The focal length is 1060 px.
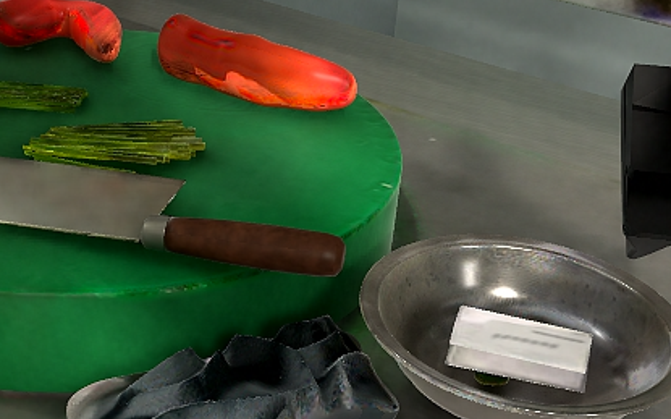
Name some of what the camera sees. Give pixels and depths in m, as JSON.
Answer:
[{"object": "silver cleaver", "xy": [312, 254], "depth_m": 0.574}]

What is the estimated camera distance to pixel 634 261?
806 millimetres

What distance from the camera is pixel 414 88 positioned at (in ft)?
3.616

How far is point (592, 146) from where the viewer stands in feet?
3.291

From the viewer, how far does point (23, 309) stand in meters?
0.560

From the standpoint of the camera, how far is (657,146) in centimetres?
39.7

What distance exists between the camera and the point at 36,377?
58.0cm

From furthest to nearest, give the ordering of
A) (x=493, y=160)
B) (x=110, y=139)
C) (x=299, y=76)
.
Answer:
1. (x=493, y=160)
2. (x=299, y=76)
3. (x=110, y=139)

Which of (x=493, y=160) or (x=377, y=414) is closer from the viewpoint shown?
(x=377, y=414)

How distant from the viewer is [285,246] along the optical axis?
1.892 feet

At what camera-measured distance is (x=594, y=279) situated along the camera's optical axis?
0.687m

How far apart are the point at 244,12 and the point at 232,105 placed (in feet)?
1.635

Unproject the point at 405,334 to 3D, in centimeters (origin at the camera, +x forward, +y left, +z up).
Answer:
(65.9, -4.3, -7.7)

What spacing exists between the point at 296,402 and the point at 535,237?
1.083 ft

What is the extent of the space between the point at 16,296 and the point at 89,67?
1.177 feet

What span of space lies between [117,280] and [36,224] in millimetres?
68

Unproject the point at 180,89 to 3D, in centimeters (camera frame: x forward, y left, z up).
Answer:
(84.4, 12.5, 9.6)
